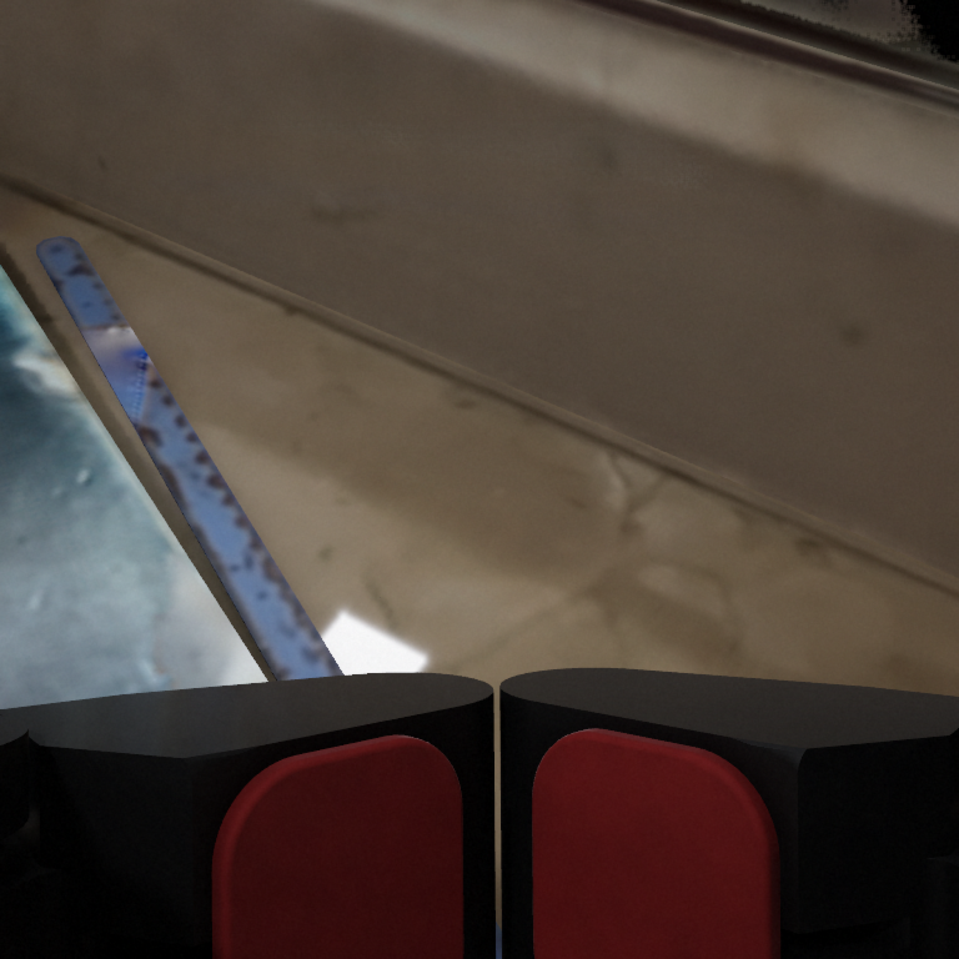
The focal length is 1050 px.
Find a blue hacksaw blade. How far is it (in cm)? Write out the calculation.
Position in the image: (205, 486)
Edge pixels: (161, 476), (205, 450)
Size in pixels = sqrt((205 - 161)^2 + (476 - 450)^2) = 51 px
Physical size ≈ 1.3 cm
Distance from the camera = focal length * physical size / size in pixels = 1050 * 1.3 / 51 = 26.8 cm
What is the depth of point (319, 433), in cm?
28.0
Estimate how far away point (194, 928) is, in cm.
9.8
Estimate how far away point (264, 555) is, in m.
0.247
